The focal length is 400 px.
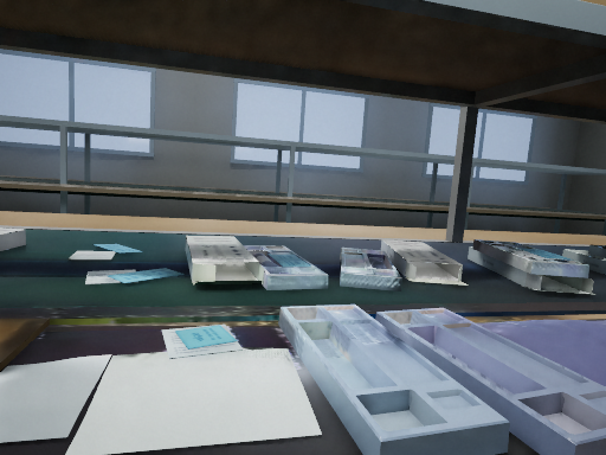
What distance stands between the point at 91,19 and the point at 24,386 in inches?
30.47

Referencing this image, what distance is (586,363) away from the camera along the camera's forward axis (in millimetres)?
394

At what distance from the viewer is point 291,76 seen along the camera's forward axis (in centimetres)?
106.3

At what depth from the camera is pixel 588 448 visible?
255 millimetres

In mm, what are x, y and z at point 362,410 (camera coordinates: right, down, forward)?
(41, 125, 273)

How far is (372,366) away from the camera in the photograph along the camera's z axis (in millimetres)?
349

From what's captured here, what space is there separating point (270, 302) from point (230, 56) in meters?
0.713

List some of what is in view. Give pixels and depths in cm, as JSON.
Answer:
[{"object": "flat white sheet", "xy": [45, 388], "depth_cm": 30.8}, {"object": "plastic tray", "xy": [355, 267], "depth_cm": 70.4}, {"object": "white carton", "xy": [416, 257], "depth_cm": 78.4}, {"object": "flat white rectangle", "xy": [186, 395], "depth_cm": 31.3}]

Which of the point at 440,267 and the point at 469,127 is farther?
the point at 469,127

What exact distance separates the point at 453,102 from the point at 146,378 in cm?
114.4

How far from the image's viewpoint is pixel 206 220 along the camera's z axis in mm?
1445

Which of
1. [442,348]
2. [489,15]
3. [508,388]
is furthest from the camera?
[489,15]

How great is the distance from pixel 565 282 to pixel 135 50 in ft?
3.548

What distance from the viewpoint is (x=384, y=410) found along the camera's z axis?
0.298 metres

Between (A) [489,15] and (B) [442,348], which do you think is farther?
(A) [489,15]

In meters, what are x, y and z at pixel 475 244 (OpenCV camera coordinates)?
(0.404, 0.040, 0.936)

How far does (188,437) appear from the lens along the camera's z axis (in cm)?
26.5

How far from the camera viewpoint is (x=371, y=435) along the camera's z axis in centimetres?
25.5
